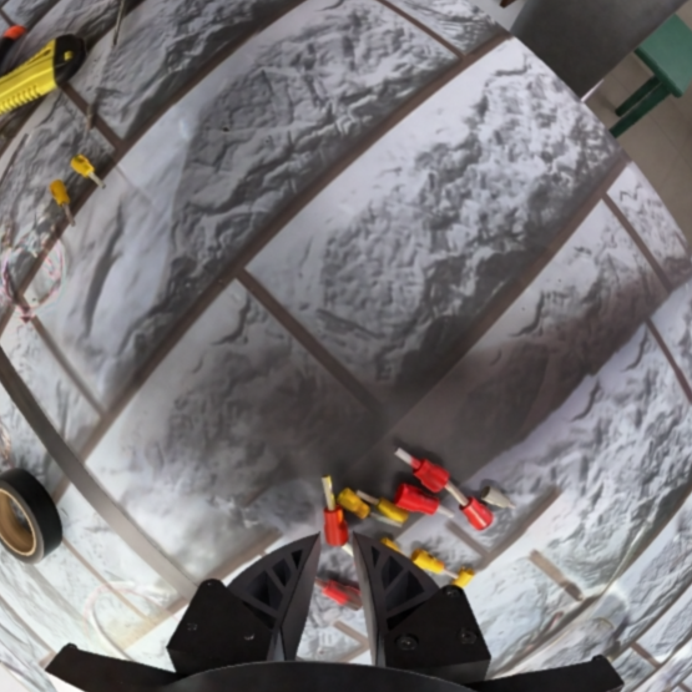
Find the depth of the yellow ferrule seen at column 348, row 504.
About 6.1 in.
quick q: the stool seen at column 667, row 52 under 42 in from the cam?
Yes.
What is the Euclidean distance between the red ferrule seen at column 337, row 529 and the yellow ferrule seen at column 348, row 504?
Estimated: 0.5 in.
The red ferrule seen at column 337, row 529 is how far from the camera?
I'd say 6.1 in.
